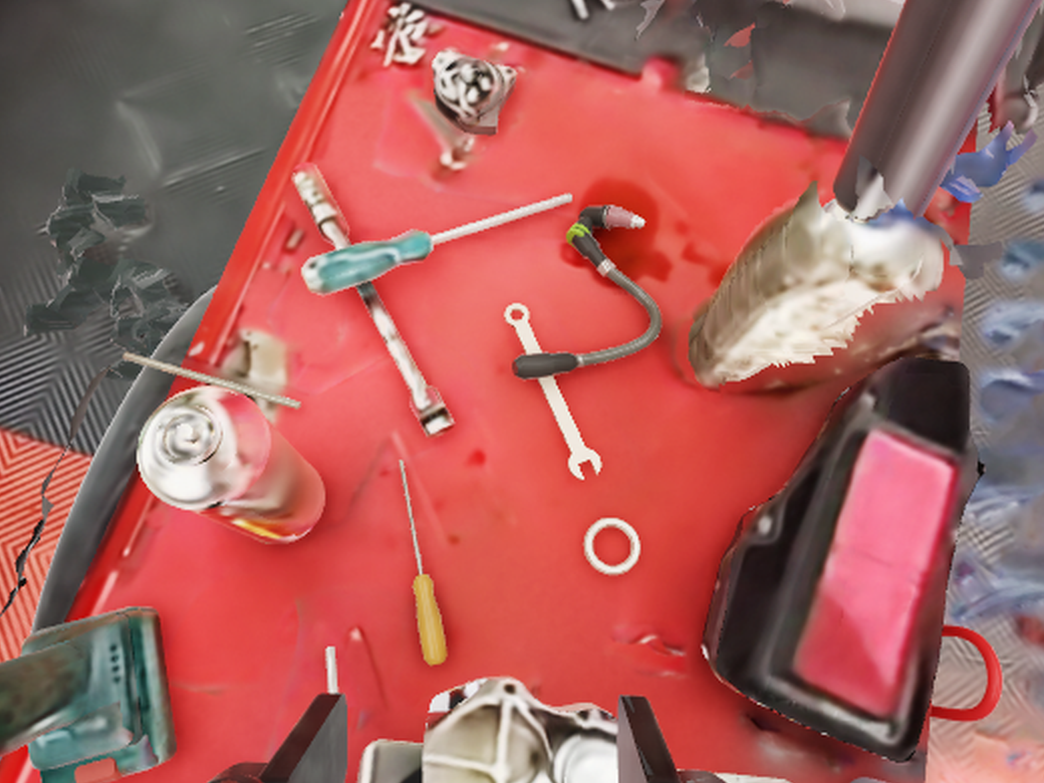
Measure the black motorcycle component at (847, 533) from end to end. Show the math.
Physical size ≈ 26.9 cm
Edges: (803, 725), (888, 363)
Size in the image = √((888 − 803)² + (725 − 363)²) = 372 px
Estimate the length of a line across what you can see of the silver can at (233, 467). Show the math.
Physical size ≈ 6.7 cm
Edges: (212, 519), (258, 407)
Size in the image = √((258 − 212)² + (519 − 407)²) = 121 px
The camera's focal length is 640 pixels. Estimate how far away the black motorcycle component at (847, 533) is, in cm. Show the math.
Depth = focal length × physical size / size in the image = 640 × 26.9 / 372 = 46.3 cm
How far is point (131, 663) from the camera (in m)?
0.394
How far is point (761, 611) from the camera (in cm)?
43.6
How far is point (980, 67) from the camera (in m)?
0.259
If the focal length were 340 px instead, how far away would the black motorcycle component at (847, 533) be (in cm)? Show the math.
Depth = focal length × physical size / size in the image = 340 × 26.9 / 372 = 24.6 cm
